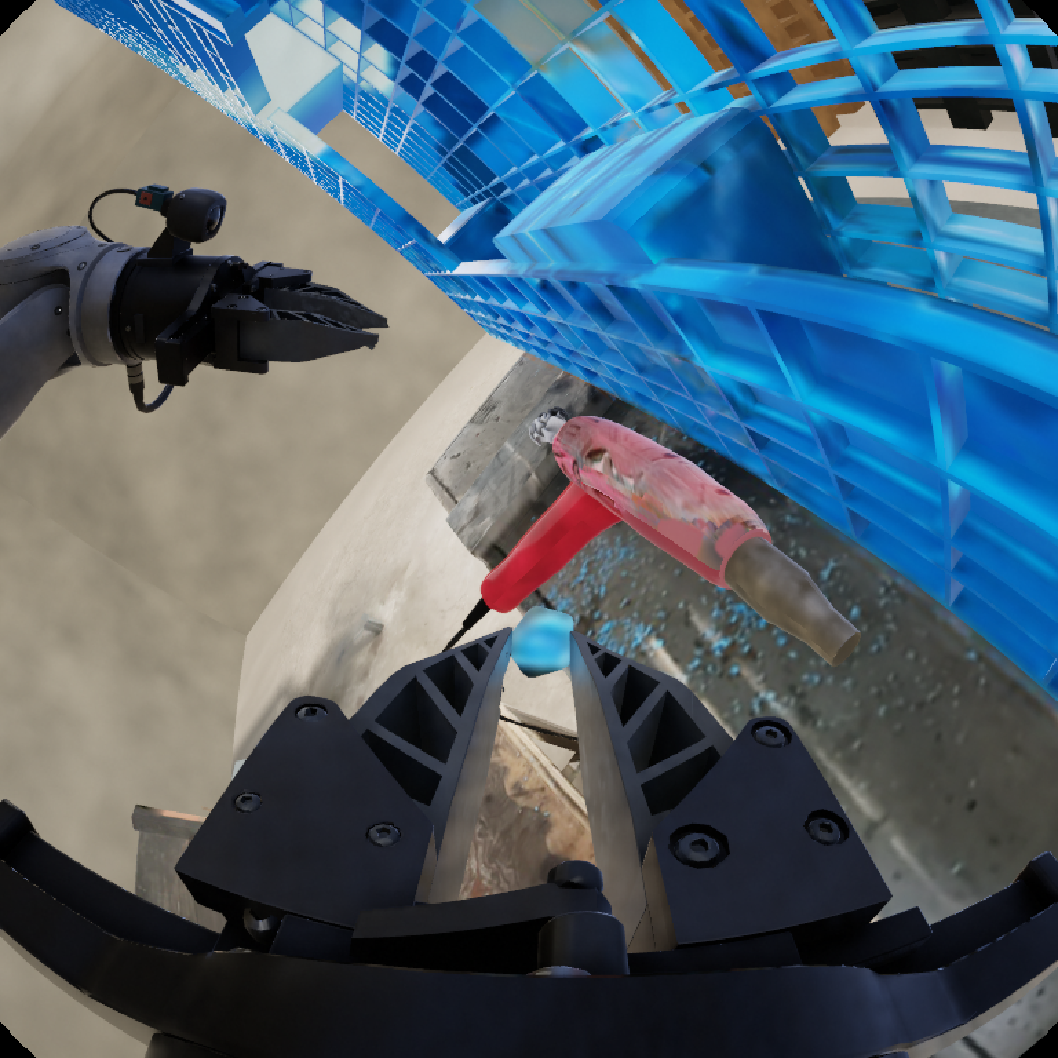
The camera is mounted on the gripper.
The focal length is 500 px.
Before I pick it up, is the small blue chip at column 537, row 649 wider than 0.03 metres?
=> no
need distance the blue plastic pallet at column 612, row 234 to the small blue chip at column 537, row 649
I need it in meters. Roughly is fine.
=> 0.19 metres
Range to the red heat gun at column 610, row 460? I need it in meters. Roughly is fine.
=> 0.34 metres
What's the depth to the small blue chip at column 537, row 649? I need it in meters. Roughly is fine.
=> 0.12 metres
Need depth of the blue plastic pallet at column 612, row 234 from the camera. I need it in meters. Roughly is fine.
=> 0.20 metres
